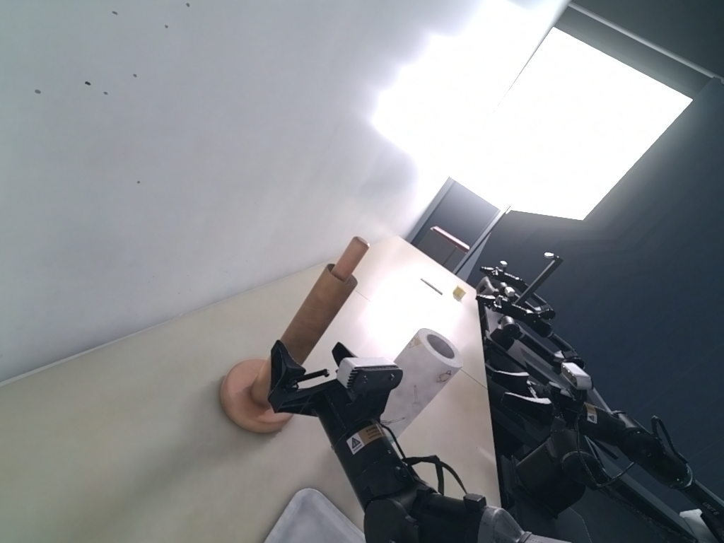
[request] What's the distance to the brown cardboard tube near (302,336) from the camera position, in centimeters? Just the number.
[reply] 42.4
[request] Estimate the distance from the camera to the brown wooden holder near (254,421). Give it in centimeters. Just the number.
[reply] 44.4
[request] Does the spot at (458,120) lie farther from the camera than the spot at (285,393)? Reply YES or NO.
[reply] YES
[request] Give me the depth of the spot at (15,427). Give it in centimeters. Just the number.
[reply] 31.8
